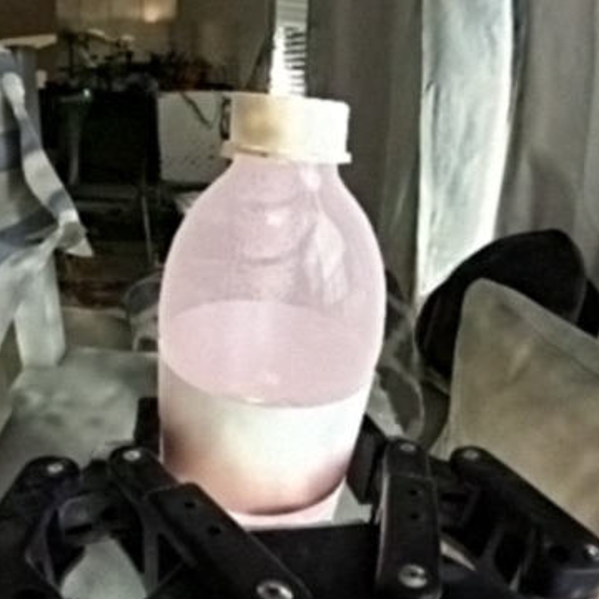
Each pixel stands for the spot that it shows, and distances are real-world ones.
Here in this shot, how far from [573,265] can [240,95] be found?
0.549 meters

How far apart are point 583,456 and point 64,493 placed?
353 millimetres

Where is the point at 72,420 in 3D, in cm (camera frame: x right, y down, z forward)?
(-14.7, 7.8, 29.1)

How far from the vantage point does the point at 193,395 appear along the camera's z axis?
0.383 ft

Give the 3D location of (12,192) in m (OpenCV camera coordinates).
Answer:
(-0.154, -0.065, 0.238)

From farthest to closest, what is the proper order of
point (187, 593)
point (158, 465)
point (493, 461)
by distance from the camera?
point (493, 461)
point (158, 465)
point (187, 593)

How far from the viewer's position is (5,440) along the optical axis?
26.2 cm

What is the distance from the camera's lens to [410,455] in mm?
128

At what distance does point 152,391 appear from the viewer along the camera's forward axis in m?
0.334

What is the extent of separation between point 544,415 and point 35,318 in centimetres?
40.0

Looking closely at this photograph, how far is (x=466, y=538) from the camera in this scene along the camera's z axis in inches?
5.01

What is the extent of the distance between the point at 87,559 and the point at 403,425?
41.7cm

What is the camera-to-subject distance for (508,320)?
0.443 m

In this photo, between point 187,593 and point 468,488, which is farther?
point 468,488

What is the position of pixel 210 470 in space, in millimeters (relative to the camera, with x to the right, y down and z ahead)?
(-22, 45, 123)

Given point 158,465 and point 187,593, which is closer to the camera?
point 187,593

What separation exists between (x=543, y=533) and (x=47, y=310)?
33.5 centimetres

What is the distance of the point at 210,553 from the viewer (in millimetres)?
75

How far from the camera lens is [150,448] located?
4.71 inches

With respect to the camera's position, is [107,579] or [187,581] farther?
[107,579]

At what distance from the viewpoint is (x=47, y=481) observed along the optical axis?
9.3cm

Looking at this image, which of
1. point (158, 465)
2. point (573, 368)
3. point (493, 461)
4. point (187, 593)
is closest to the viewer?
point (187, 593)

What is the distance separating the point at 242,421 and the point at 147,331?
0.402 m
